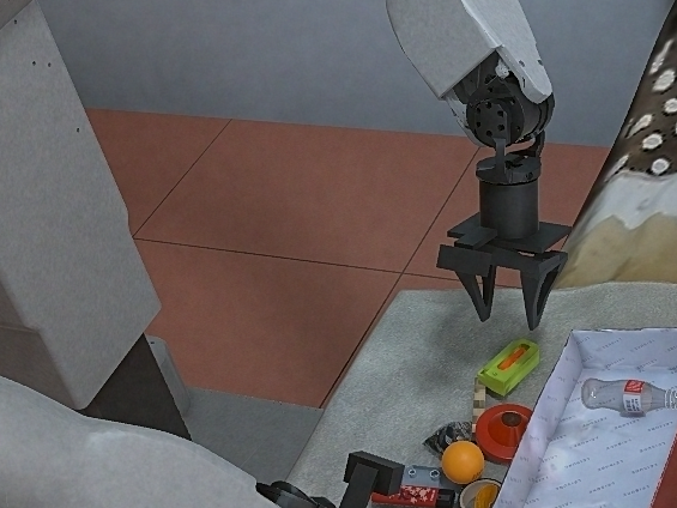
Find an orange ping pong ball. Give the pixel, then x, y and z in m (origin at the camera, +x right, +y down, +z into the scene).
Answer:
[466,459], at (0.122, 0.195, 1.255)

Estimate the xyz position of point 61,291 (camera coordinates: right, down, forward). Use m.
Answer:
(-0.274, 0.037, 1.323)

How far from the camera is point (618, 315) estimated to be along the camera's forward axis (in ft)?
4.641

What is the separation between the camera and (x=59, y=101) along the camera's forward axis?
50.85 inches

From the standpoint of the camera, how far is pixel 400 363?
144.4 cm

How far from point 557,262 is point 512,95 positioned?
0.587 ft

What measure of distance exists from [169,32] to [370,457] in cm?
186.7

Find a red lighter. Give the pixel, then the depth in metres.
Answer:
[415,499], 1.268 metres

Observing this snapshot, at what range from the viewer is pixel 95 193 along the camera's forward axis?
4.440 ft

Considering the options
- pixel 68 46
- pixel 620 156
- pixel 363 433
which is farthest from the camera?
pixel 68 46

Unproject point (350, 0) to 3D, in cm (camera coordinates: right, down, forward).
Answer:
(2.3, -48.5, 253.5)

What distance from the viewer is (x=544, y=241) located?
124.9 centimetres

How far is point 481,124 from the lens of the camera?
4.007 feet

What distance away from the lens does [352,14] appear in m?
2.555

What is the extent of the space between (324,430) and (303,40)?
55.20 inches

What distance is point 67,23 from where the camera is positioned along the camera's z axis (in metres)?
2.931

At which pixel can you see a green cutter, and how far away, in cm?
(508,364), 136.8 cm

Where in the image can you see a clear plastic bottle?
[630,403]

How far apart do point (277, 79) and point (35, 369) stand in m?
1.492

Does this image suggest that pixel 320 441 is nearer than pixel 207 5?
Yes

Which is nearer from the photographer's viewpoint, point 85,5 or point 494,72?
point 494,72
